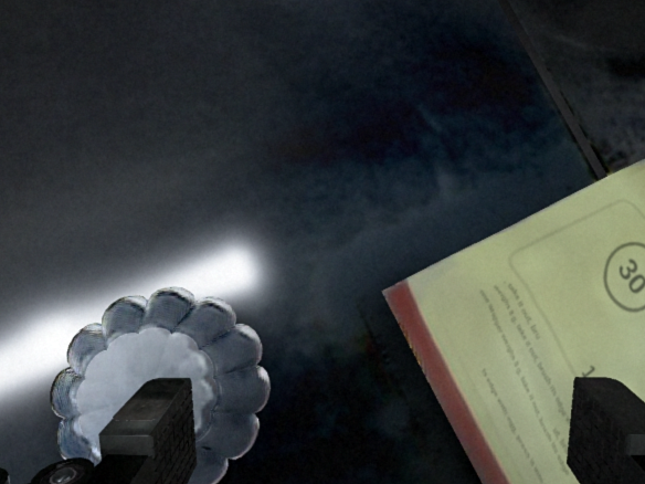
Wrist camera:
Input: how much deeper in the frame is the spot at pixel (638, 356) than the spot at pixel (587, 477)
Output: About 9.0 cm further away.
Input: how much deeper in the frame is the spot at pixel (167, 58) than the spot at pixel (202, 347)
Output: About 4.3 cm further away.
Input: Give the depth of the spot at pixel (535, 451) relative to the camera.
Output: Close to 15.8 cm.
Input: Say how far the spot at pixel (638, 356) is from the spot at pixel (202, 347).
Output: About 15.4 cm.
Input: What is the distance between the camera and the spot at pixel (270, 324)?
Output: Roughly 16.2 cm.
Input: So how far away from us is the spot at pixel (332, 365) in this picture?
Output: That's 16.1 cm.
